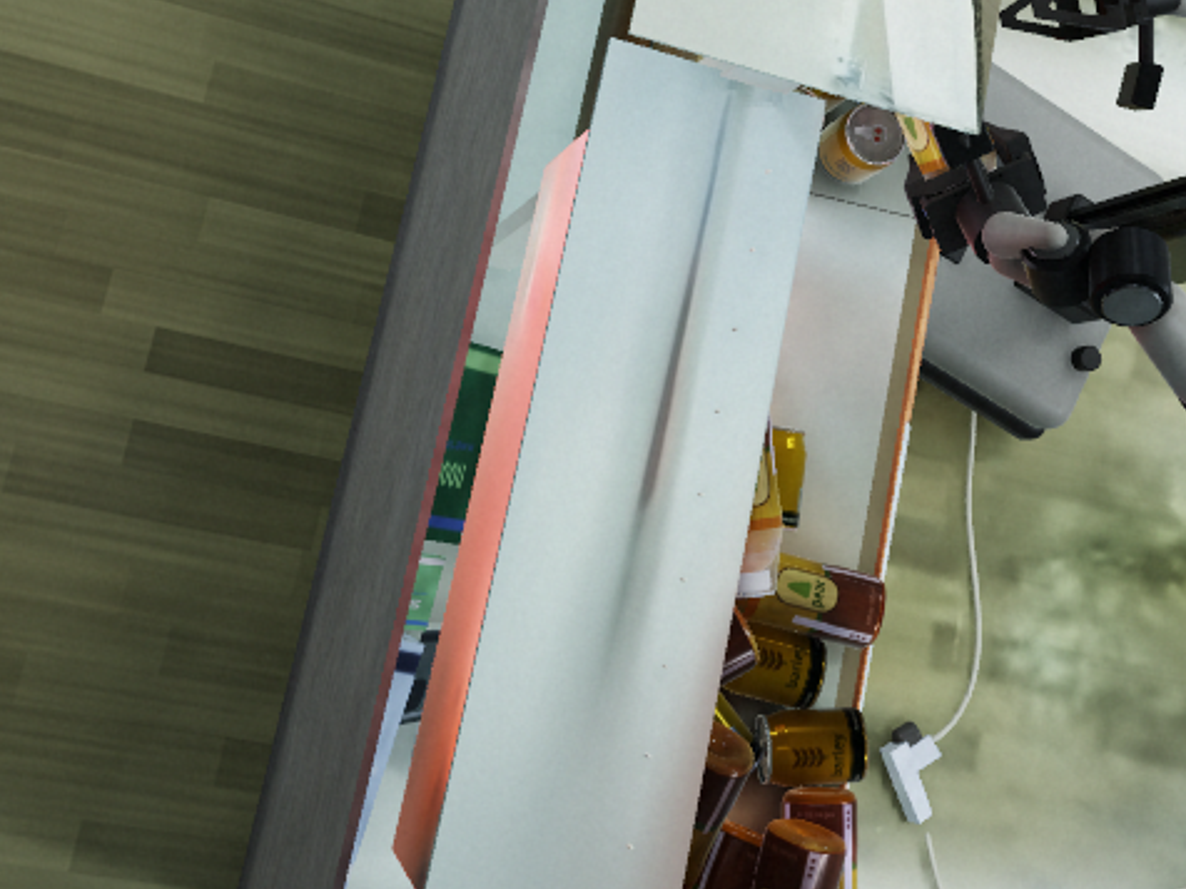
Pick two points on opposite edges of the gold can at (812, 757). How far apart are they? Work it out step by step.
True size ≈ 6.3 cm
Endpoints: (810, 710), (814, 784)
Apparent size = sqrt((814 - 810)^2 + (784 - 710)^2) = 74 px
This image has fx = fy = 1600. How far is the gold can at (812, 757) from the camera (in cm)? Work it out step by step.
Distance from the camera = focal length * true size / apparent size = 1600 * 6.3 / 74 = 136.2 cm
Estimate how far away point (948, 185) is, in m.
1.387
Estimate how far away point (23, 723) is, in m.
2.125
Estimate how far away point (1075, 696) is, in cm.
260.6
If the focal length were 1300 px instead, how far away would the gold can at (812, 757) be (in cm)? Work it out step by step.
Distance from the camera = focal length * true size / apparent size = 1300 * 6.3 / 74 = 110.7 cm
